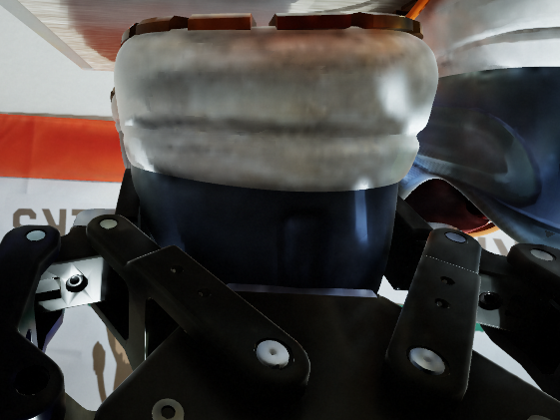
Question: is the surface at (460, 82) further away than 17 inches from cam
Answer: No.

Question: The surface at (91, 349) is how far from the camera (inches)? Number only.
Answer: 31.9

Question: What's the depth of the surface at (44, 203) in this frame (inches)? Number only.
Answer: 28.9

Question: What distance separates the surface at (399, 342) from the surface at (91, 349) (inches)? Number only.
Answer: 33.9

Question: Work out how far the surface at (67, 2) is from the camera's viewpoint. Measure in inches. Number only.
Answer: 8.1

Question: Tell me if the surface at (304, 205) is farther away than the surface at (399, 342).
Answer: Yes.

